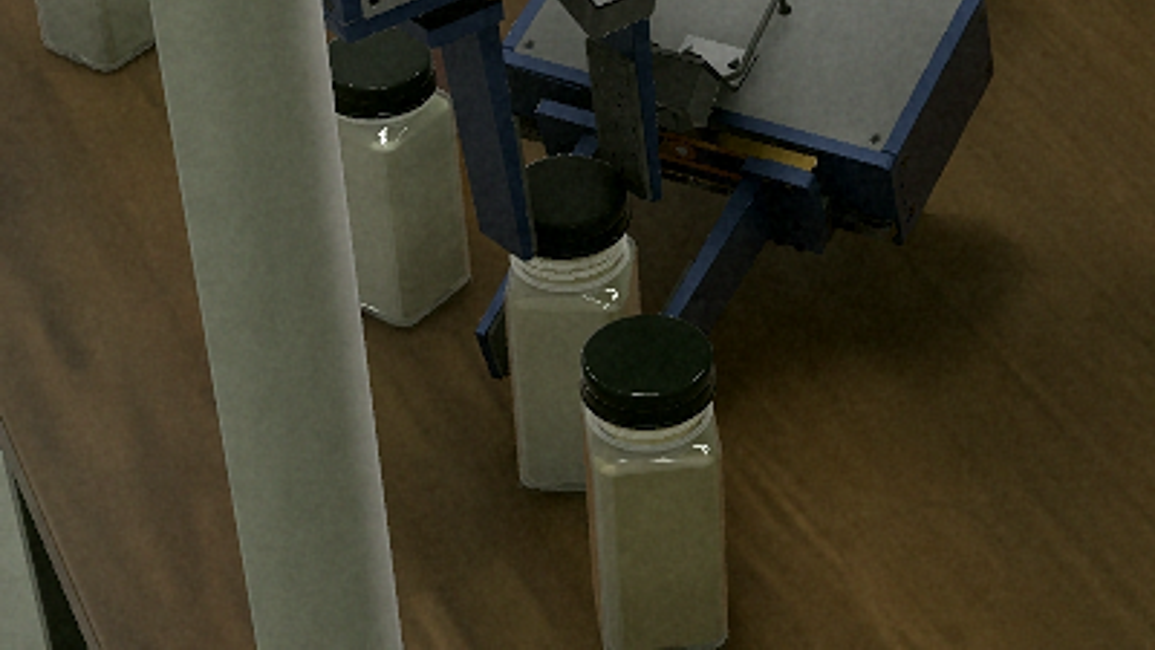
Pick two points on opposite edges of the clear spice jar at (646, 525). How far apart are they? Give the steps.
Physical size: about 4.1 cm
Edges: (589, 528), (724, 523)
Size in the image = sqrt((724 - 589)^2 + (528 - 523)^2) = 135 px
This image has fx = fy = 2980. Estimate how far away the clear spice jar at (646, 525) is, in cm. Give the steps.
Depth = focal length * physical size / size in the image = 2980 * 4.1 / 135 = 90.5 cm
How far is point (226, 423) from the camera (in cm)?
38.6
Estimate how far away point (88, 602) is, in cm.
96.8
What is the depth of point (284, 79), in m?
0.352
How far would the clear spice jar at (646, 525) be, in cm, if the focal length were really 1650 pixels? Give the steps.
Depth = focal length * physical size / size in the image = 1650 * 4.1 / 135 = 50.1 cm
